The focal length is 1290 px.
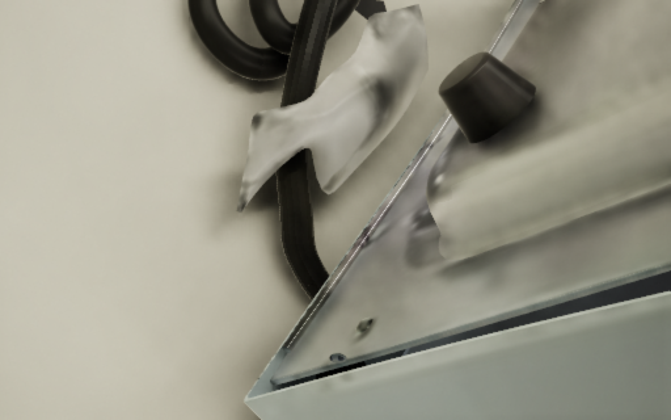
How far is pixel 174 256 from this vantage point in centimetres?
32.4

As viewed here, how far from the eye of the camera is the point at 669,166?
22.7 centimetres

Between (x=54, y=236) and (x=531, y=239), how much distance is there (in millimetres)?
118

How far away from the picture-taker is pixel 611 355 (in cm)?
21.3

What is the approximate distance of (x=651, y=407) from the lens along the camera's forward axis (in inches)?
8.54

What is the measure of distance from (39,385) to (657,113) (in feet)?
0.500

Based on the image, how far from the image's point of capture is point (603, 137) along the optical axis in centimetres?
23.3

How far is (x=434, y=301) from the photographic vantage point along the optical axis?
10.30 inches

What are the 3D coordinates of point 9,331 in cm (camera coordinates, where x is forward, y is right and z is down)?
(29.3, -7.4, 2.7)

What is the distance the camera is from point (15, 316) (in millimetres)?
295

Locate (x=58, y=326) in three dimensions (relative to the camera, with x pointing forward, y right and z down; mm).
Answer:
(300, -64, 27)

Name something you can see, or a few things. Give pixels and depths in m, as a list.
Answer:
- black power cord [329, 133]: 0.329 m

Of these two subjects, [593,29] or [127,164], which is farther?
[127,164]

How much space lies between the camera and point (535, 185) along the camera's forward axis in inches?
9.76

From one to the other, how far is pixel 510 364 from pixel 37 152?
0.136 metres

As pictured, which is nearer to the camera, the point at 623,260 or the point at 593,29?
the point at 623,260

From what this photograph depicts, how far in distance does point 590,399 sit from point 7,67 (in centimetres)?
16.5

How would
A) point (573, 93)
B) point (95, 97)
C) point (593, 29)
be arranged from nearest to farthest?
point (573, 93) → point (593, 29) → point (95, 97)
